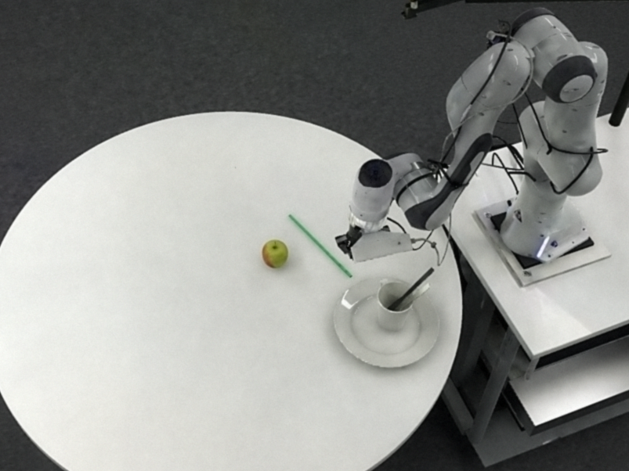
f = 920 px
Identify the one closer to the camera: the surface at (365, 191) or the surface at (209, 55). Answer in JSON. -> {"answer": "surface at (365, 191)"}
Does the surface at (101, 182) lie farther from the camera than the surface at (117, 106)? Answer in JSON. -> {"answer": false}
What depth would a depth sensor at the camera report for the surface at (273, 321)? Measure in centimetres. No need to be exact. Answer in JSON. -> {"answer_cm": 228}
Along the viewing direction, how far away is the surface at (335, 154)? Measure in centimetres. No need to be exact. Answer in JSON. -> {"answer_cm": 261}
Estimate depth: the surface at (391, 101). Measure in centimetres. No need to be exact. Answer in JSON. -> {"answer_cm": 377}
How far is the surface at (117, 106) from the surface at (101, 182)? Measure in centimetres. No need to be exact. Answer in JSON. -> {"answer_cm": 126}
